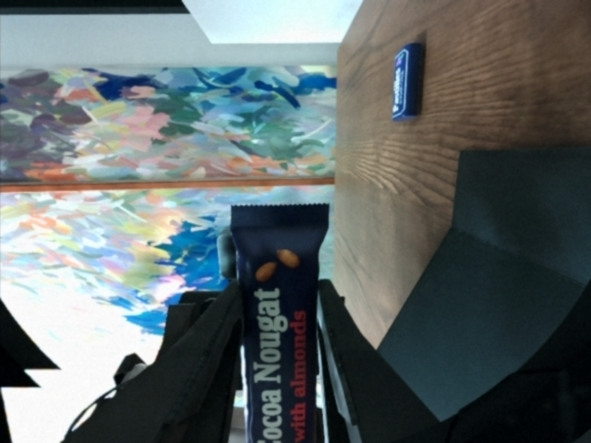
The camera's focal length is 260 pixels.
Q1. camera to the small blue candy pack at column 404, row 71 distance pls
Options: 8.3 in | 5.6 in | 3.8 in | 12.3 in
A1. 12.3 in

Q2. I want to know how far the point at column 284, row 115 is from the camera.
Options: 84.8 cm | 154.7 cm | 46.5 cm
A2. 84.8 cm

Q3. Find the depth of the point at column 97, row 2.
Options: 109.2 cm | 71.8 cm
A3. 71.8 cm

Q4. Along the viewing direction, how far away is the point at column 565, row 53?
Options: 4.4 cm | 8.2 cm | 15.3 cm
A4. 15.3 cm

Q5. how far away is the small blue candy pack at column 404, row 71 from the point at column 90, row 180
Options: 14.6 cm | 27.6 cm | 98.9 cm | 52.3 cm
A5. 98.9 cm

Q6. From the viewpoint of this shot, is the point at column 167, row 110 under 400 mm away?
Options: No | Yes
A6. No

